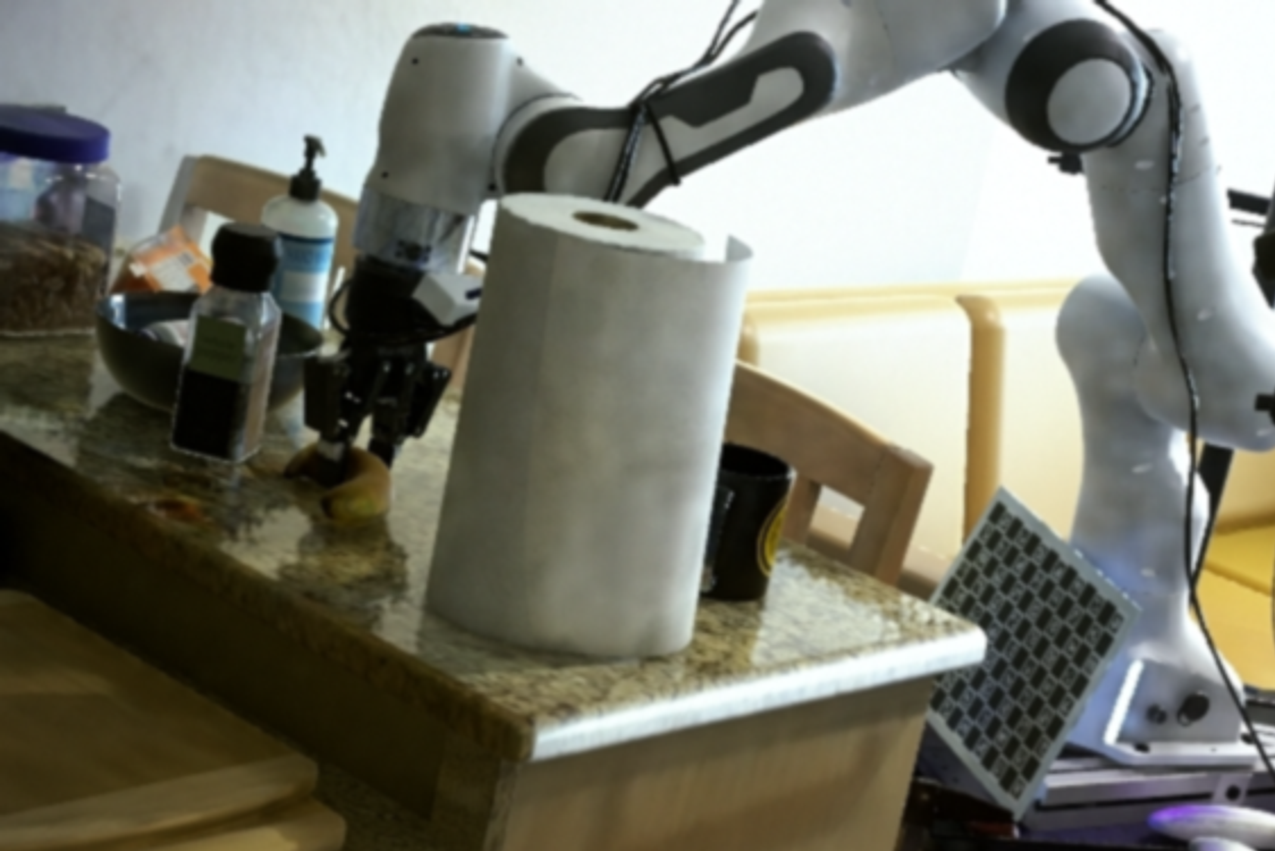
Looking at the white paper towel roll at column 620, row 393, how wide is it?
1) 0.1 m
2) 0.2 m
2) 0.2 m
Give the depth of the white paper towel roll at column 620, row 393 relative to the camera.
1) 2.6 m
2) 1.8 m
2) 1.8 m
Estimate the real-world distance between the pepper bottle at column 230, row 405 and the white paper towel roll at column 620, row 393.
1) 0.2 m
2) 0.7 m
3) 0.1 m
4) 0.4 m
4) 0.4 m
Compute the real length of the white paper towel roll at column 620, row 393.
0.3 m
